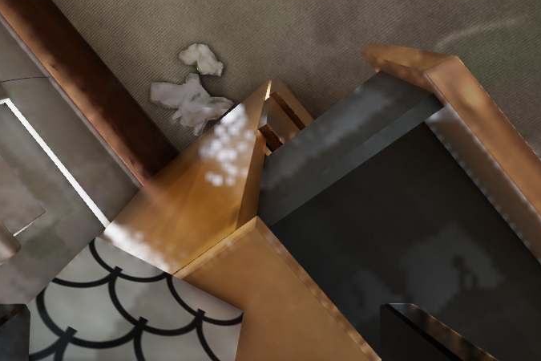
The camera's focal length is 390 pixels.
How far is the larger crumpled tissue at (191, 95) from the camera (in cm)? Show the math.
Real span ≈ 12.0 cm
Opposite edges: (173, 119), (201, 83)
Span in the image = √((201 - 173)² + (119 - 83)²) = 46 px
Distance from the camera = focal length · real span / span in the image = 390 · 12.0 / 46 = 101.7 cm
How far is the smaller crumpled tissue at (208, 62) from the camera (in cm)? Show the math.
Real span ≈ 10.9 cm
Opposite edges: (186, 48), (221, 71)
Span in the image = √((221 - 186)² + (71 - 48)²) = 42 px
Distance from the camera = focal length · real span / span in the image = 390 · 10.9 / 42 = 101.2 cm
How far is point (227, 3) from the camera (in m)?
0.96
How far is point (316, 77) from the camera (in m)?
0.97
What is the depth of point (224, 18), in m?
0.97
